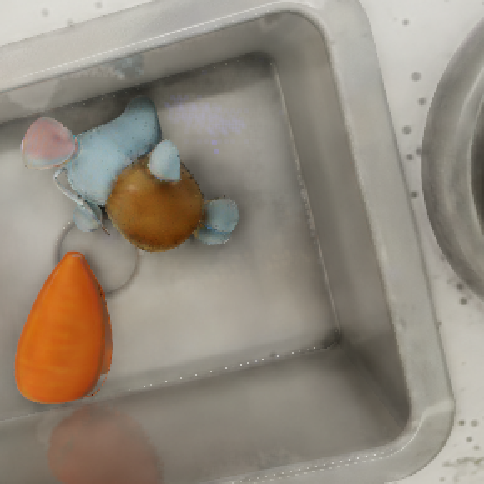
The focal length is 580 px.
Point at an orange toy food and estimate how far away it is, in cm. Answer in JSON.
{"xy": [65, 339], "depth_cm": 26.3}
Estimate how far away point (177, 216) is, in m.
0.237
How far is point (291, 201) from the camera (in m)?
0.265
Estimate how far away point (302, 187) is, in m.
0.263
